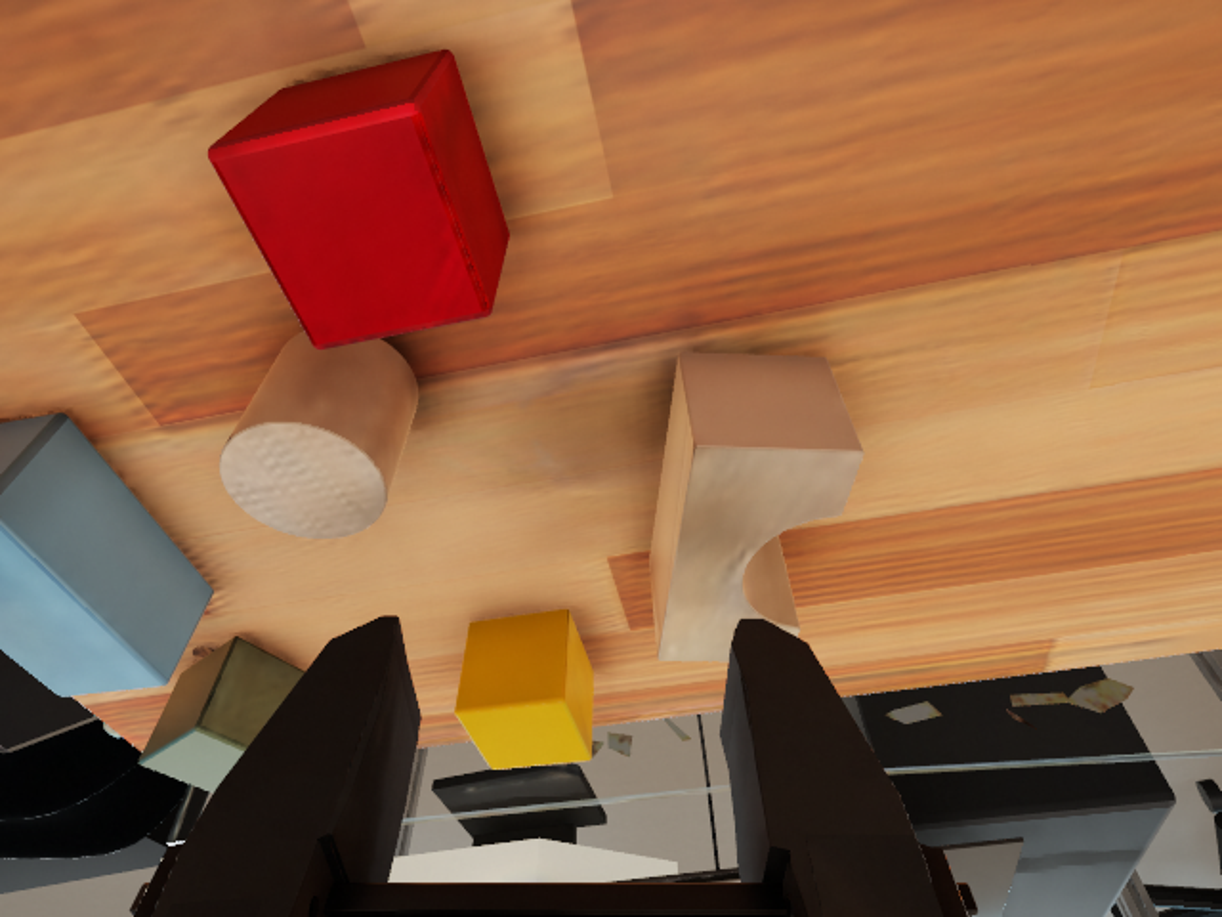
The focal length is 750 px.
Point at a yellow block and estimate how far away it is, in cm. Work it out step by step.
Position in the image: (516, 671)
Edges: (516, 615), (531, 765)
Apparent size = √((531 − 516)² + (765 − 615)²) = 151 px
Real size ≈ 4.0 cm
Distance = focal length × real size ÷ apparent size = 750 × 4.0 ÷ 151 = 19.9 cm
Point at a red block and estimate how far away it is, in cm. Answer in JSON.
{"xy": [379, 170], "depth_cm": 9.6}
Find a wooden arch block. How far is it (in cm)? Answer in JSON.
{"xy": [753, 440], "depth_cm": 12.8}
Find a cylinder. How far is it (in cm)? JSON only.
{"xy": [319, 411], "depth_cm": 12.5}
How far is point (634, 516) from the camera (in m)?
0.180
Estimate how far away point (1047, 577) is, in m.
0.195
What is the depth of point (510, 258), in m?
0.136
